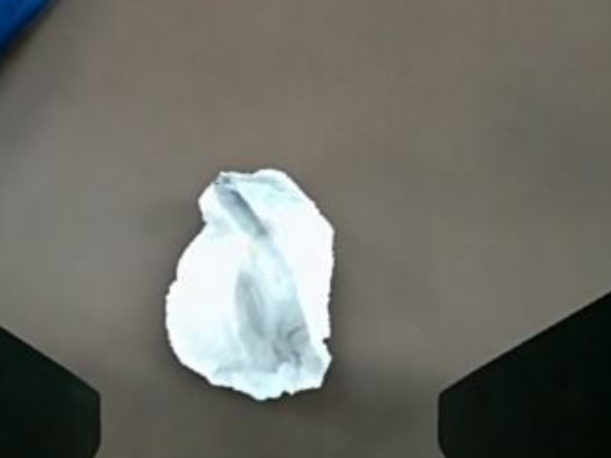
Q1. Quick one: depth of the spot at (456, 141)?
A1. 0.223 metres.

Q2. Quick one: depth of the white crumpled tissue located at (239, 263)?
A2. 0.167 metres.

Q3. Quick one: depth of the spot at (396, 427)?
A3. 0.179 metres.

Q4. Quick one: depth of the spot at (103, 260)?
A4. 0.183 metres.

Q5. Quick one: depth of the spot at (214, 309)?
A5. 0.161 metres.

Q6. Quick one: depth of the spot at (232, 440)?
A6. 0.170 metres.

